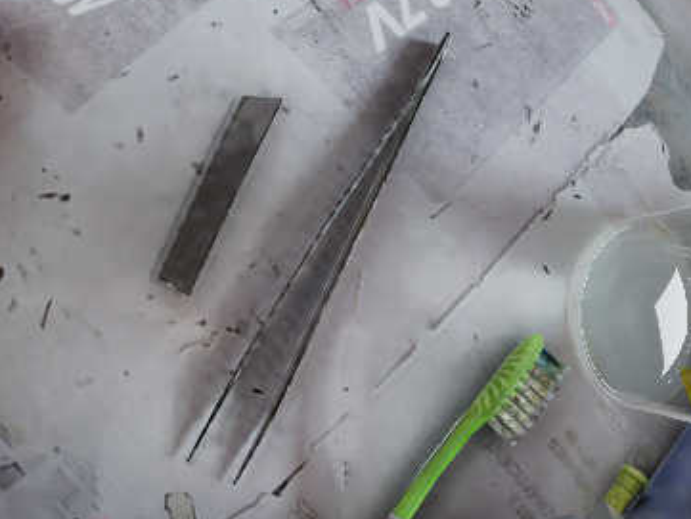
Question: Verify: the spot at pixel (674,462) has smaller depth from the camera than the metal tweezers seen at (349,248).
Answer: nope

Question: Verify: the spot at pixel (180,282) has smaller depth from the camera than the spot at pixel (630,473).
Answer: yep

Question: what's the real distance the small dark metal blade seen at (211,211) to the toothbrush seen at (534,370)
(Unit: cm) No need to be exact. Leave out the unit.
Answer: 10

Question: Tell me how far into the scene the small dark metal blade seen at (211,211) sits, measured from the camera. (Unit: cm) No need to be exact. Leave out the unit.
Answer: 14

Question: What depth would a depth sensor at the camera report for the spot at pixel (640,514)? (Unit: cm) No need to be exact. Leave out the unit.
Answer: 16

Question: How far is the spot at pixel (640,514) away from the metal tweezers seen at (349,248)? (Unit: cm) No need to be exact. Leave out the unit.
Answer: 14

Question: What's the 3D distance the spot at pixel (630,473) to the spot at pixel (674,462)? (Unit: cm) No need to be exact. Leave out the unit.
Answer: 2

